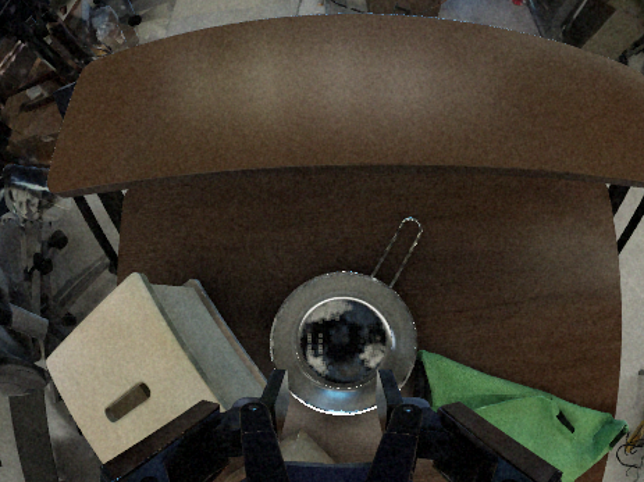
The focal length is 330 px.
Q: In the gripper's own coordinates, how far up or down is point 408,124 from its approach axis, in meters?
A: up by 0.15 meters
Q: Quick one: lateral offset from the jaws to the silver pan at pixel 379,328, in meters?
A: right by 0.04 meters
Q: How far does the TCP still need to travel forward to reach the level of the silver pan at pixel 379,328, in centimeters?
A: 15 centimeters
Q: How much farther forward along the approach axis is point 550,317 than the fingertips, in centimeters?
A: 15 centimeters
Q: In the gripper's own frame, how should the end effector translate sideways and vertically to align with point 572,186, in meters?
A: right by 0.30 meters, then up by 0.14 meters
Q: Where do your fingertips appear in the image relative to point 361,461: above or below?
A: above
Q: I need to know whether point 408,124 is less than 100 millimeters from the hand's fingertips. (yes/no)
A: no
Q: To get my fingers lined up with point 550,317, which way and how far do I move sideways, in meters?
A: right by 0.24 meters
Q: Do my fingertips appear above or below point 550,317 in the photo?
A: below
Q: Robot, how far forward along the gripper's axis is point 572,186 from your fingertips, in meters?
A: 0.18 meters
